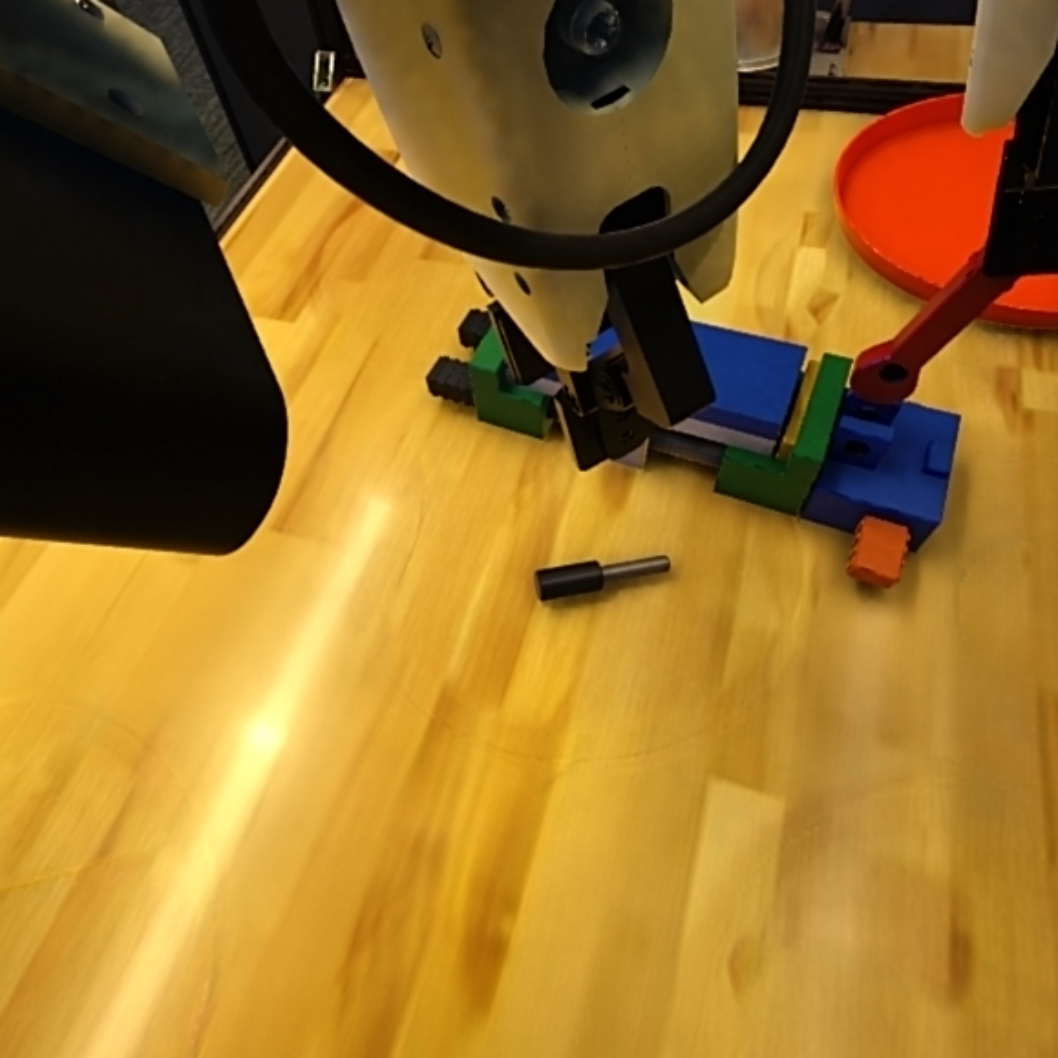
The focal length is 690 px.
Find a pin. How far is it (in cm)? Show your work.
Pixel: (549, 585)
Endpoints: (535, 586), (670, 562)
Apparent size = √((670 − 535)² + (586 − 562)²) = 137 px
Physical size ≈ 7.8 cm
Distance = focal length × physical size / apparent size = 690 × 7.8 / 137 = 39.3 cm
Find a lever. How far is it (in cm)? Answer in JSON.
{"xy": [932, 326], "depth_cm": 31.0}
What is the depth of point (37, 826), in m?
0.36
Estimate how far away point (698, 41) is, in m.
0.11
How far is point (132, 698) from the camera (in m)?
0.39
